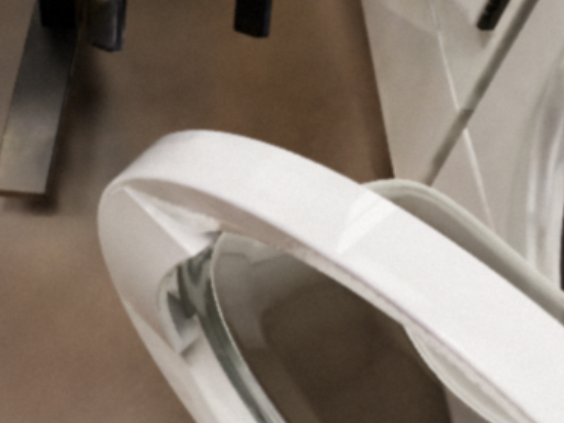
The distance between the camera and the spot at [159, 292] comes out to 639 mm.
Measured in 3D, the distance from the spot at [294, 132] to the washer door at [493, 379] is 1008 mm.
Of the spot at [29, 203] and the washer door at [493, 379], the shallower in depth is the washer door at [493, 379].
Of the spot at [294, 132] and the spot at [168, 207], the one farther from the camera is the spot at [294, 132].
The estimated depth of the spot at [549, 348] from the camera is 409 mm.
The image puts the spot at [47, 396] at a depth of 1170 mm.
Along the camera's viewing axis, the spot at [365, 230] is 442 mm out.
